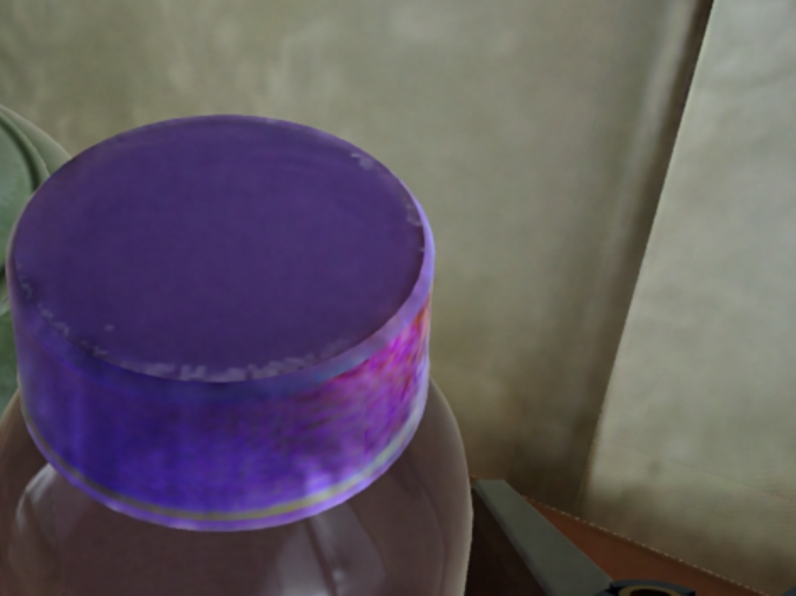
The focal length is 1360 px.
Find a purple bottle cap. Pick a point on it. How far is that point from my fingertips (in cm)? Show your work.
Where the fingertips would meet: at (229, 543), depth ≈ 19.7 cm
Purple bottle cap: at (261, 267), depth ≈ 14.4 cm
Ahead = object depth − fingertip depth = 14.4 − 19.7 = -5.3 cm
Right of the fingertips ≈ 0.3 cm
Down from the fingertips ≈ -4.5 cm
Total distance = √(ahead² + right² + down²) = √((-5.3)² + 0.3² + (-4.5)²) = 7.0 cm
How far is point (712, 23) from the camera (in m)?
0.279
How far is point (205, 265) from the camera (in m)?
0.144
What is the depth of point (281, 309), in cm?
13.9
